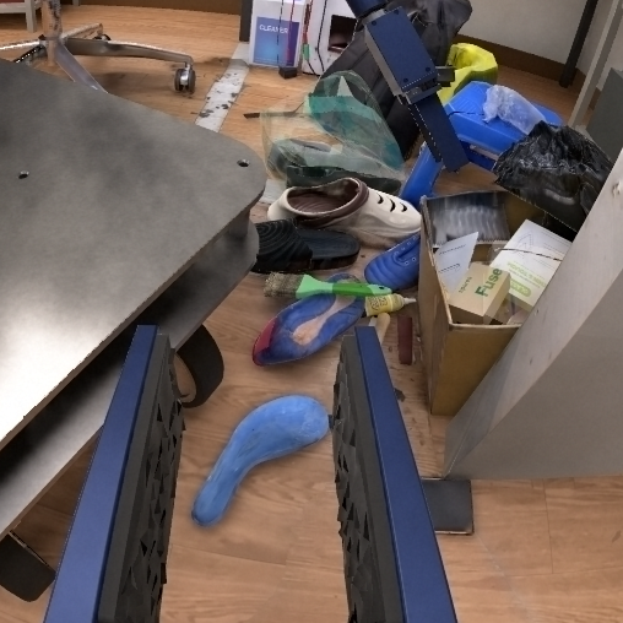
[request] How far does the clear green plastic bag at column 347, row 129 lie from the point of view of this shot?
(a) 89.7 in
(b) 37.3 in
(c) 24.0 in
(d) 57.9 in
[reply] (b)
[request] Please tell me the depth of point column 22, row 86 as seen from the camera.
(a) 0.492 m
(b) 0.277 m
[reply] (a)
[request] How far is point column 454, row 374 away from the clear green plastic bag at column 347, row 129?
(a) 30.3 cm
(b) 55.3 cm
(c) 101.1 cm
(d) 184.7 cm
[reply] (b)
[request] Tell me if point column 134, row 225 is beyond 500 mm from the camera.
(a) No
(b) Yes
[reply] (a)
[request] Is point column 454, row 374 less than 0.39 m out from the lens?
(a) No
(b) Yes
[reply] (a)
